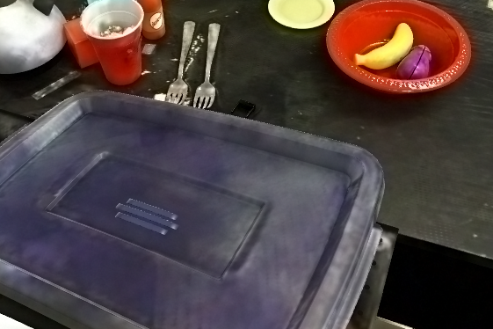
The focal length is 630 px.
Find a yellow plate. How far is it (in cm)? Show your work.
Position in the image: (318, 4)
Edge pixels: (268, 7), (334, 7)
Size in the image = 334 − 268 = 66 px
Actual size ≈ 9.6 cm
Depth = focal length × actual size / size in the image = 630 × 9.6 / 66 = 91.6 cm
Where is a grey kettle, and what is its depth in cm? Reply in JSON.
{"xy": [30, 23], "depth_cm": 82.0}
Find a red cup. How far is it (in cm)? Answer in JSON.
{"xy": [127, 74], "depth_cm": 82.2}
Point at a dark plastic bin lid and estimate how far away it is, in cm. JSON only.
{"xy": [155, 230], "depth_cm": 54.4}
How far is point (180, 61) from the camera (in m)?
0.852
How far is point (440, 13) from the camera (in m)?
0.819
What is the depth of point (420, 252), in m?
0.896
